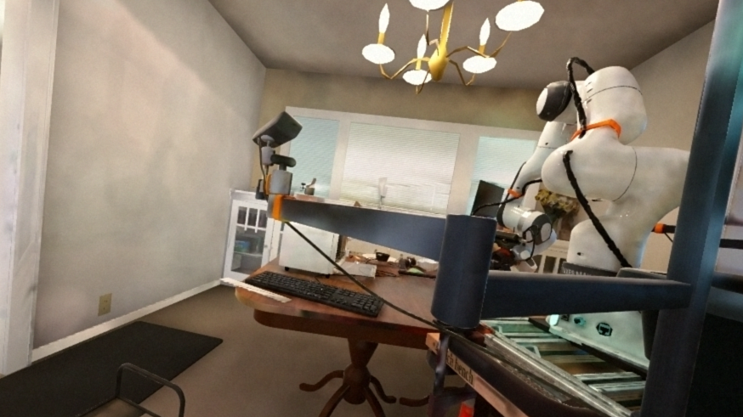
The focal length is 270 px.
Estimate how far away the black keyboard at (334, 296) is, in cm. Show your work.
Physical size: about 45.0 cm
Endpoints: (251, 276), (381, 308)
Size in pixels = sqrt((381 - 251)^2 + (308 - 276)^2) = 134 px
Depth = focal length * physical size / size in pixels = 270 * 45.0 / 134 = 90.7 cm
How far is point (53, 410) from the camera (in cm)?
119.6
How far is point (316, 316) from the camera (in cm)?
75.8
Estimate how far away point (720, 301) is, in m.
0.276
